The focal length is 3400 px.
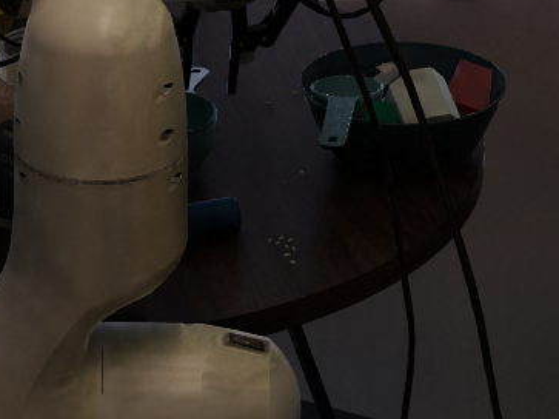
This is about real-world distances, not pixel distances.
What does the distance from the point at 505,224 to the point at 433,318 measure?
143 millimetres

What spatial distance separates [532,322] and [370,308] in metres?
0.189

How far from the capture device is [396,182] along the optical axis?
2.867 m

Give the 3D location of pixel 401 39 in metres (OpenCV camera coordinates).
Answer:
(0.112, -0.157, 3.141)

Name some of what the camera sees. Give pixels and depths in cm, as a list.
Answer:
- blue cylinder [205, 227]: 275.3 cm

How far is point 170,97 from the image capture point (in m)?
2.092

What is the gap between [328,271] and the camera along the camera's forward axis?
8.922 feet

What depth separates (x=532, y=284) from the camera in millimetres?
3908

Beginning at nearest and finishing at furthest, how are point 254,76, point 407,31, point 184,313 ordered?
point 184,313 → point 254,76 → point 407,31

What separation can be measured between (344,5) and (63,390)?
5.304 feet

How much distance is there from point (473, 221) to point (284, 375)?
1.676 meters

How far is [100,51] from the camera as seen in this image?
2.058 m

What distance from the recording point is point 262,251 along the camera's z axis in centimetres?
275.1

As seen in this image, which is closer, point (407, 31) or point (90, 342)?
point (90, 342)

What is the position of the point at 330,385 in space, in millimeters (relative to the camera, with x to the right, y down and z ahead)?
(59, 204, 3947)

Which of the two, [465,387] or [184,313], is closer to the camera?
[184,313]

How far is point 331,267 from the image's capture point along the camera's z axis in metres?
2.727

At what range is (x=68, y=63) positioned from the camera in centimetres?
206.3
